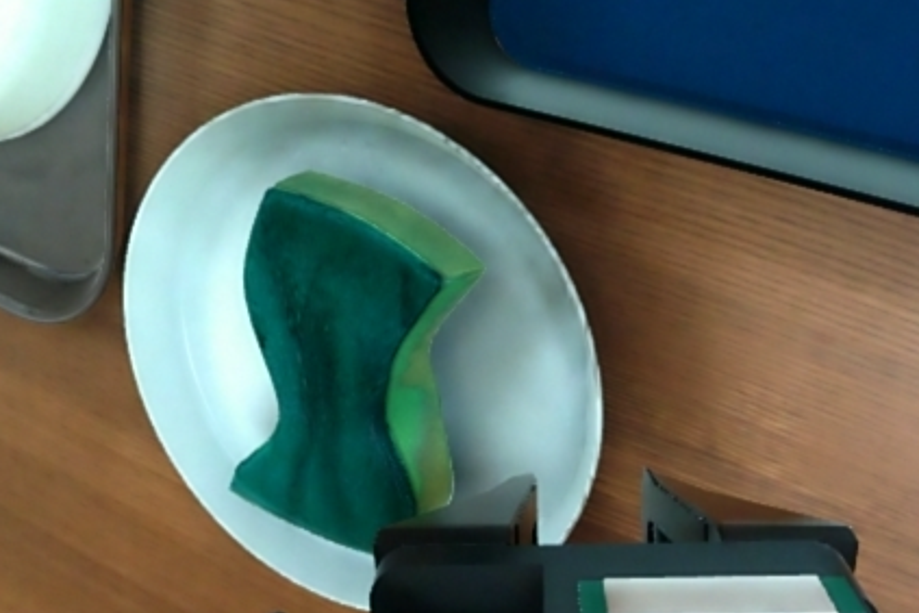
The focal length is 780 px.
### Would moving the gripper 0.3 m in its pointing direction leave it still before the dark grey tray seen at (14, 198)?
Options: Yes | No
No

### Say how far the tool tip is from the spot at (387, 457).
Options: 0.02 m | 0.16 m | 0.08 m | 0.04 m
0.08 m

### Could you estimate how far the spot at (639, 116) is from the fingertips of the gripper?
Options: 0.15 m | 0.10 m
0.10 m

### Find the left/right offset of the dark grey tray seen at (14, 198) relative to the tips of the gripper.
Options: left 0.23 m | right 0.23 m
left 0.23 m

